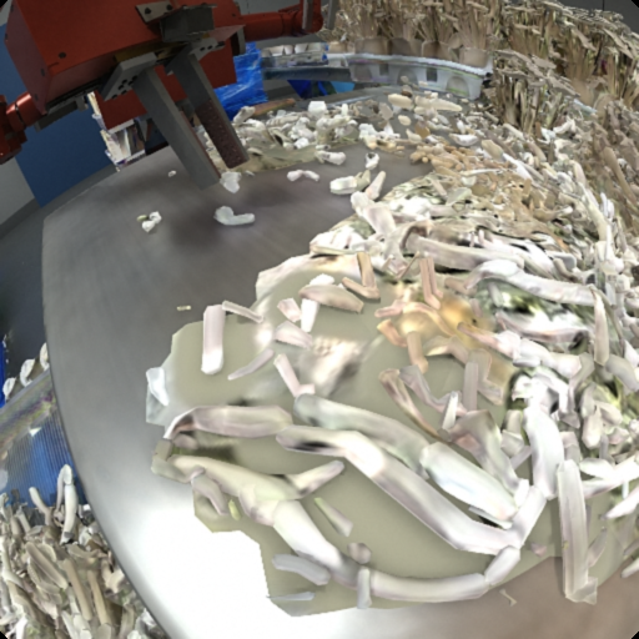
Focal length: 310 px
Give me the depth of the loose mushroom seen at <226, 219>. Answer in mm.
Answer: 225 millimeters
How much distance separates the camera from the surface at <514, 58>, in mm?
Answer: 297 millimeters
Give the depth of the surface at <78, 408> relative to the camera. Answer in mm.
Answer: 132 millimeters
